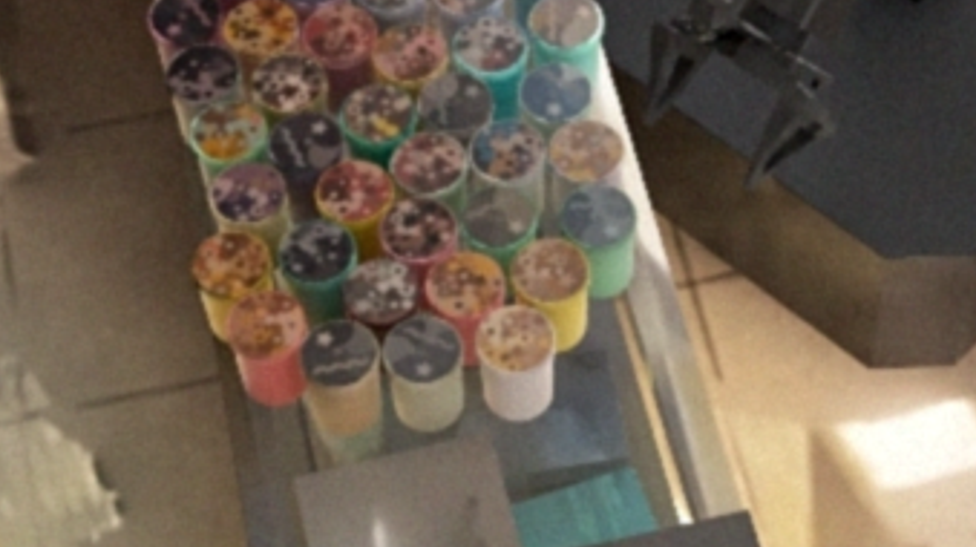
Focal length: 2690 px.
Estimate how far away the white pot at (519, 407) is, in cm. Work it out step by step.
Physical span ≈ 4.3 cm
Edge pixels: (483, 394), (552, 389)
Span in pixels = √((552 − 483)² + (394 − 389)²) = 69 px
Depth = focal length × physical span ÷ span in pixels = 2690 × 4.3 ÷ 69 = 167.6 cm
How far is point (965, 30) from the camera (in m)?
2.721
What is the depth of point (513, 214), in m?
1.704
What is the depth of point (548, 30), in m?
1.787
